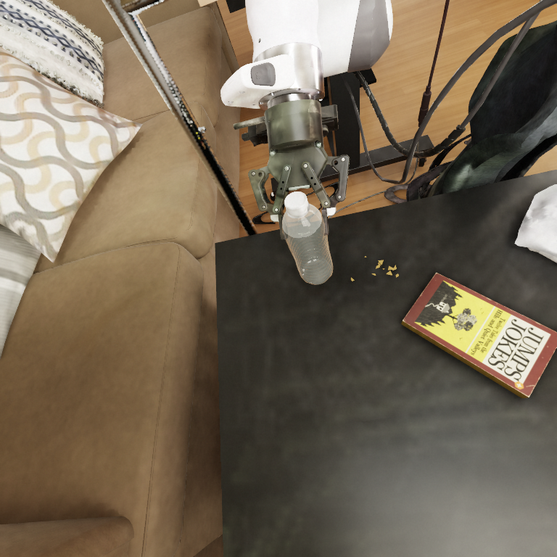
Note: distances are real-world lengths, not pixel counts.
**need distance the spot at pixel column 424, row 169 to the spot at pixel column 61, row 74**
1352mm.

**need distance the yellow soft cover book at pixel column 492, row 326 to the metal clothes rack at pixel column 127, row 12**
607mm.

**need distance the spot at pixel column 455, row 372 to the clear plastic bottle at pixel column 315, row 250**
282mm.

**need distance the spot at pixel column 523, row 246 to the spot at pixel column 125, row 325**
755mm.

**need distance the spot at pixel column 191, row 535 to the spot at pixel column 260, row 439**
320mm.

**Depth comparison between the spot at pixel column 191, row 535 and the clear plastic bottle at pixel column 315, row 250: which is farther?**
The spot at pixel column 191, row 535.

**how far away is the spot at pixel column 455, row 372 from the camera in this shot**
437mm.

**Depth estimate for the yellow soft cover book at pixel column 492, row 326, please.**
434mm.

